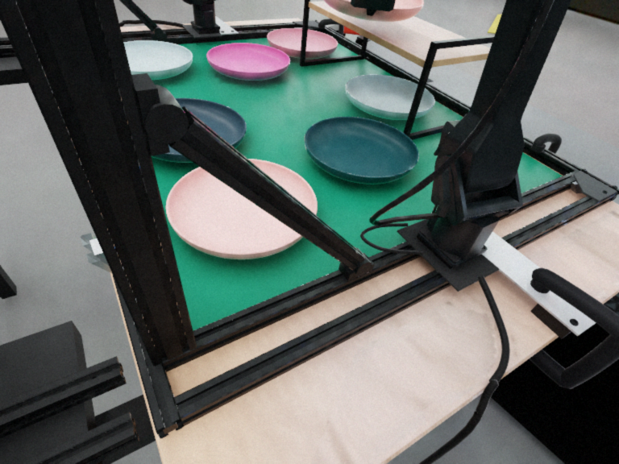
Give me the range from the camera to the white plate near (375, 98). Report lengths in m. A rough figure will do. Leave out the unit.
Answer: 0.82
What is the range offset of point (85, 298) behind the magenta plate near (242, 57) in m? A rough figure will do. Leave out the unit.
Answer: 0.32
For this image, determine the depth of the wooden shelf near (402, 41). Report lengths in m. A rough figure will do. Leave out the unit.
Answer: 0.68
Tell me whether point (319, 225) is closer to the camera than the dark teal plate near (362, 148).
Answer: Yep
